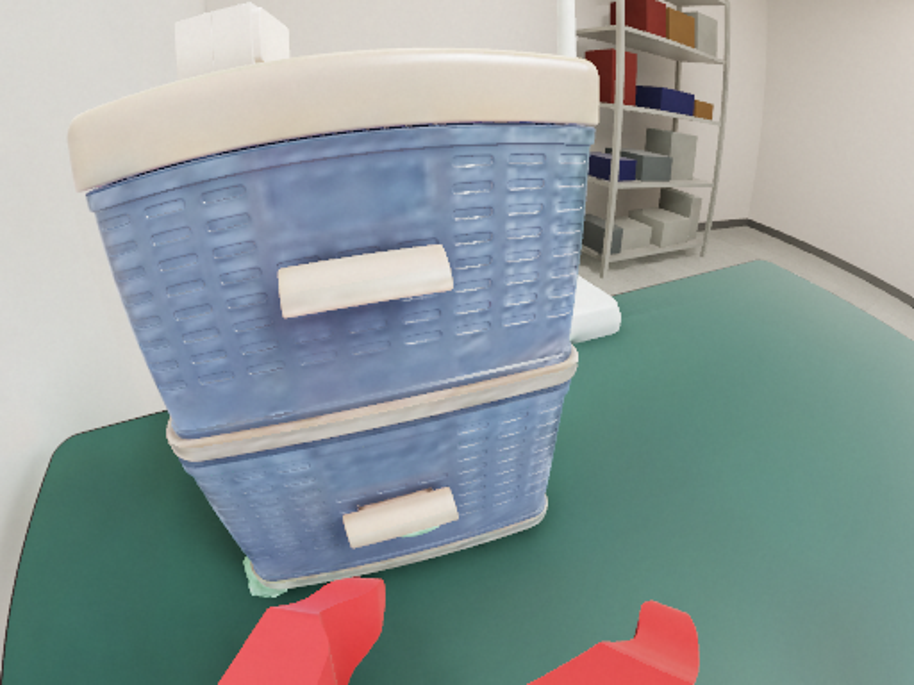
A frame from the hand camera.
Query: What distance is point x=804, y=548 from the camera at? Report lengths in millimeters. Tell me briefly.
Result: I'd say 136 mm.
Query: What distance is point x=522, y=177 from the camera at? Report lengths in millimeters. Tell me briefly.
Result: I'd say 93 mm.
Query: What distance is point x=698, y=448 from the camera at? Report lengths in millimeters. Tell me briefly.
Result: I'd say 199 mm.
